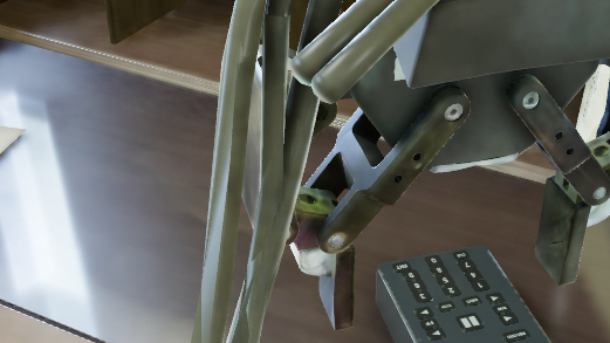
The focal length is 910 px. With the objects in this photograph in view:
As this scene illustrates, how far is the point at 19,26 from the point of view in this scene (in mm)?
703

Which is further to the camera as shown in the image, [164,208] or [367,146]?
[164,208]

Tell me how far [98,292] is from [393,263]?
5.76 inches

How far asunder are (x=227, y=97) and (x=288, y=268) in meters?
0.333

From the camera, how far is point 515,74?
11.03 inches

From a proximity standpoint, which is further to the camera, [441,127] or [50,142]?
[50,142]

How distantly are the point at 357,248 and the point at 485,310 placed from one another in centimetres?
9.8

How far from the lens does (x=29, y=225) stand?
0.501 metres

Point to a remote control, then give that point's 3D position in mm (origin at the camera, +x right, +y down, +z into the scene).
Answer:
(477, 307), at (76, 60, 400)

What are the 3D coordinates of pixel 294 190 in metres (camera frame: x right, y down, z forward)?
(-0.002, 0.003, 0.153)

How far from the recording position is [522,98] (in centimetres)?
27.7

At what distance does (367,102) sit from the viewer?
27.3cm

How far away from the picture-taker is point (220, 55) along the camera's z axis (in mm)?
658

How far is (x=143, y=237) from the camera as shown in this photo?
19.32 inches

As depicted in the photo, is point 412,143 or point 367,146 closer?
point 412,143

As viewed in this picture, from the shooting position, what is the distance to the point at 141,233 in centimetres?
49.3

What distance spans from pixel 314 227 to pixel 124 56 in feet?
1.304

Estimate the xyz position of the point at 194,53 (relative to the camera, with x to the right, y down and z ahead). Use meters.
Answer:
(-0.079, -0.085, 0.662)
